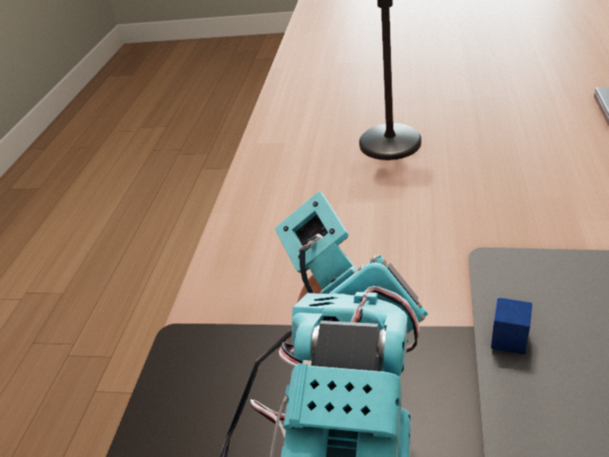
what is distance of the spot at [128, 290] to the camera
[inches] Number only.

69.7

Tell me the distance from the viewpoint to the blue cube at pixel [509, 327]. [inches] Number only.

19.5

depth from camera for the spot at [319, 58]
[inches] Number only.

42.0

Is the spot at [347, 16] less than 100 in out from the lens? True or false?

true

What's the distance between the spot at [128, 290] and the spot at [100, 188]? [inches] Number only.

24.5

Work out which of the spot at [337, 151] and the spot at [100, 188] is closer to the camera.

spot at [337, 151]

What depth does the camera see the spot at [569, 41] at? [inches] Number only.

39.2

